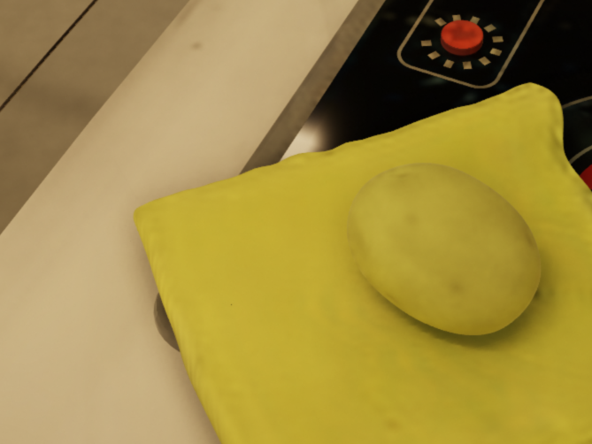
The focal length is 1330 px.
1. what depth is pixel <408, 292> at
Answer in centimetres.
Somewhere near 28.6 centimeters.
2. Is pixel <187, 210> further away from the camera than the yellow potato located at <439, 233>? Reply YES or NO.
YES.
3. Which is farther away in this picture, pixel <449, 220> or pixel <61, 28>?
Pixel <61, 28> is deeper.
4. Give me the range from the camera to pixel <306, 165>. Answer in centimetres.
The camera is 33.3 centimeters from pixel <306, 165>.
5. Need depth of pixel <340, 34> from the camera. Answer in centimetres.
Its depth is about 37.5 centimeters.
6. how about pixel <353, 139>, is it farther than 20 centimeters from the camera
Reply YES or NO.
YES.
